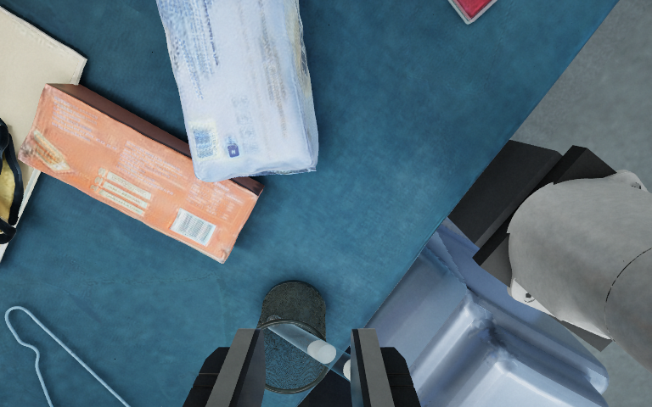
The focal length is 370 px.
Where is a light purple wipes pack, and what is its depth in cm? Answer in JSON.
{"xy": [263, 67], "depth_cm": 29.7}
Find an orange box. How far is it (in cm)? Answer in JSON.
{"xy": [142, 168], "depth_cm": 37.4}
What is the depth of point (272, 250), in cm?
45.7
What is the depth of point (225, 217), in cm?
39.1
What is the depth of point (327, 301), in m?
0.476
